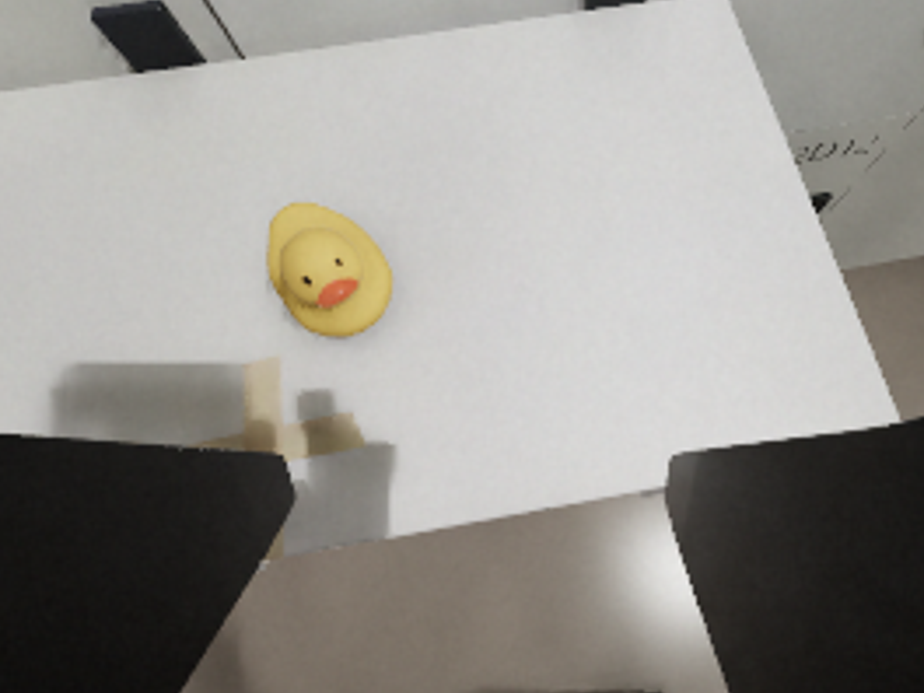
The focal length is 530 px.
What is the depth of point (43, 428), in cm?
33.6
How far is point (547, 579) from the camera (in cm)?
99.9
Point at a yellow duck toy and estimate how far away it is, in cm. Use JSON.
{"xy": [334, 260], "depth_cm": 30.2}
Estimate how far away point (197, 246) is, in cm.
37.9
